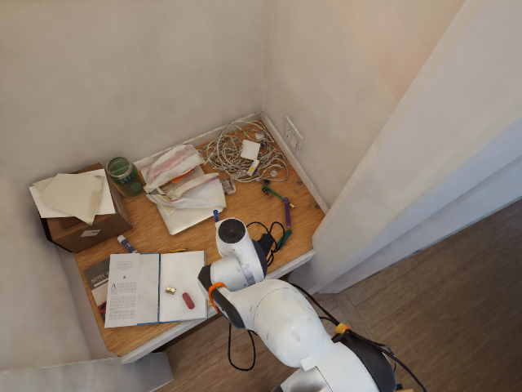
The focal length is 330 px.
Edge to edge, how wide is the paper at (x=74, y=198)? Roughly 18.5 cm.
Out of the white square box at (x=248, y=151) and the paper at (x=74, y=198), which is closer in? The closer one is the paper.
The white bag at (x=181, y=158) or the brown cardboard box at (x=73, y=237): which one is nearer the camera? Going with the brown cardboard box.
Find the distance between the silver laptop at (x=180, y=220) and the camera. About 124.6 cm from the camera.
